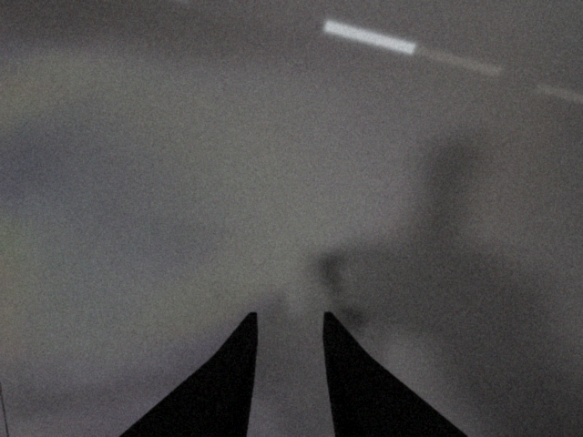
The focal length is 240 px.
| remaining gripper advance to the point at (503, 99) (inches) | 3.1 |
| the point at (162, 350) left-right offset from the jaws (inches) | left: 4.0 |
| the point at (152, 94) left-right relation to gripper | left |
| jaw alignment to the point at (503, 99) (inches) | right: 5.0, up: 3.7 |
